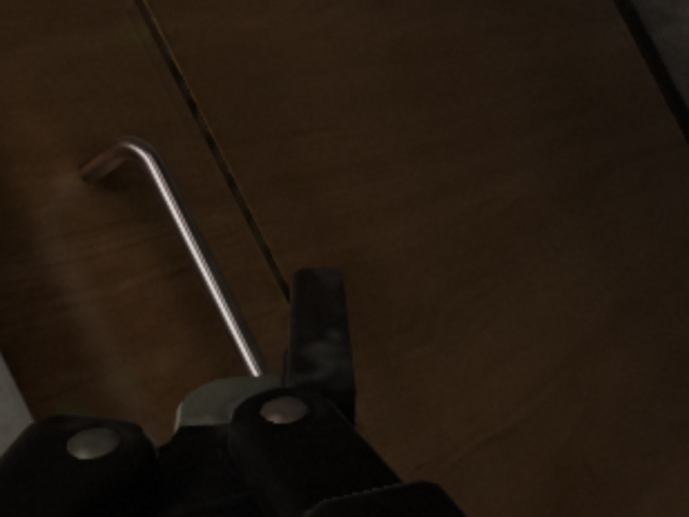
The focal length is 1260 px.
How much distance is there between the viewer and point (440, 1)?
0.746m

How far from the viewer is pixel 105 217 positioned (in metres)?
0.437

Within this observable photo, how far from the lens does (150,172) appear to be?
420mm

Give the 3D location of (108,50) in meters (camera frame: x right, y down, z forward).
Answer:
(-0.090, -0.079, 0.481)

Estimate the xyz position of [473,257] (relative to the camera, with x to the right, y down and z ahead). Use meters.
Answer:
(0.065, 0.000, 0.640)

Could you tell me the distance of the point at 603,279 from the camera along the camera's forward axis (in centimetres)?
75.3

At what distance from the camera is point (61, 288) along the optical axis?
40.5 cm

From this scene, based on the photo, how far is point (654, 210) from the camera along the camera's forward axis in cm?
87.0

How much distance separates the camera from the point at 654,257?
32.79 inches

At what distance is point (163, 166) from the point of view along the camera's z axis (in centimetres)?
42.1

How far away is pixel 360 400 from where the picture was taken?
1.675 feet

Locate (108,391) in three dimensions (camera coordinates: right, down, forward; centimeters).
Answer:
(-7.6, 4.3, 40.1)
